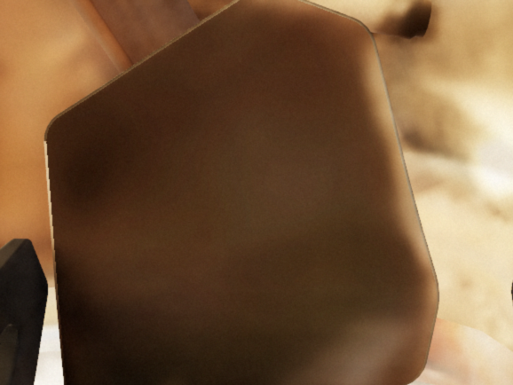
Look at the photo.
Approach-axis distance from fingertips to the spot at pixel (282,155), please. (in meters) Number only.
0.009

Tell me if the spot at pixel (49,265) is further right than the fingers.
No.

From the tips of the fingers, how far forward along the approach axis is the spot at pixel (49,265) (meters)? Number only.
0.016

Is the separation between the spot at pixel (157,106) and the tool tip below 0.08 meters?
Yes.

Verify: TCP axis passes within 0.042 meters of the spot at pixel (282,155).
Yes.

